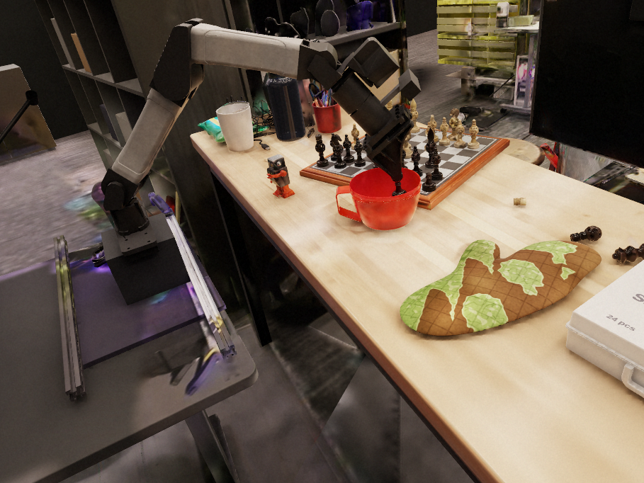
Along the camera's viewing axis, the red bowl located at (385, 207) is 83.5 cm out.
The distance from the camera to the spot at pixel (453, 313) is 63.7 cm.
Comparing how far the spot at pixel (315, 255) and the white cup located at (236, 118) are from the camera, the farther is the white cup located at (236, 118).
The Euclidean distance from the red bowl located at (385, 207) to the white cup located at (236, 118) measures 65.4 cm.
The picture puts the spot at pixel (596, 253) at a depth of 70.9 cm.
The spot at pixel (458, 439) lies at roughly 50.7 cm from the camera.
